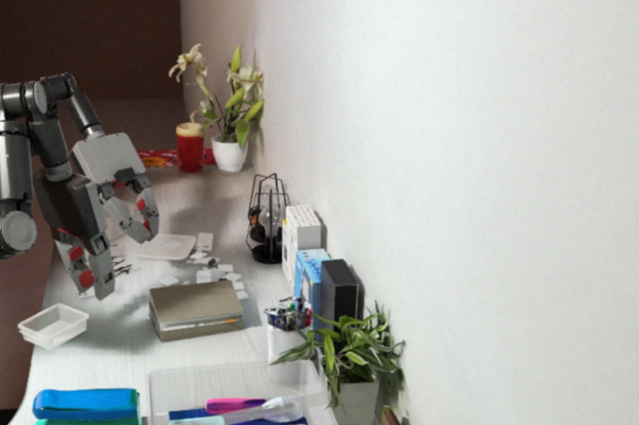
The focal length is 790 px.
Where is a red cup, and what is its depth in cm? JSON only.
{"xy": [192, 148], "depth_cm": 252.2}
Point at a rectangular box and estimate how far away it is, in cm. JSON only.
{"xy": [214, 307], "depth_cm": 165.3}
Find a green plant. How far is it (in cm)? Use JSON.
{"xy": [358, 394], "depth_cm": 133.5}
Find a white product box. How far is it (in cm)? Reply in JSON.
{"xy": [309, 233], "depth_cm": 169.5}
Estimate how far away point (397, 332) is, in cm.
128.4
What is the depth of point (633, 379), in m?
0.665
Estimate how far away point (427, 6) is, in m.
1.071
